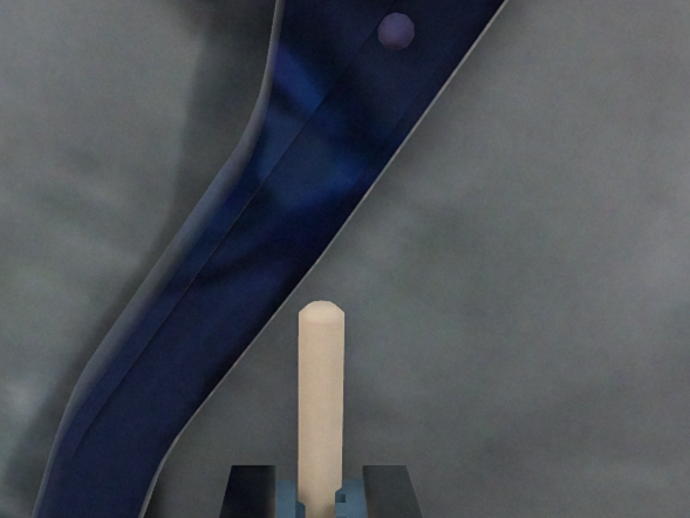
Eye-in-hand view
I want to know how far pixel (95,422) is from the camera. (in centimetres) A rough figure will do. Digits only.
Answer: 14
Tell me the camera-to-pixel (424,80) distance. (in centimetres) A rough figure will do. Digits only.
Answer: 13
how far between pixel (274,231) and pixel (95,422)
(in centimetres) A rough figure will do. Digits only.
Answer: 3
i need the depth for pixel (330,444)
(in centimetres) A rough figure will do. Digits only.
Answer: 12
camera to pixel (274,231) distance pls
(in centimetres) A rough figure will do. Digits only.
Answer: 13
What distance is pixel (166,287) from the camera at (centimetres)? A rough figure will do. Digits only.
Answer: 14
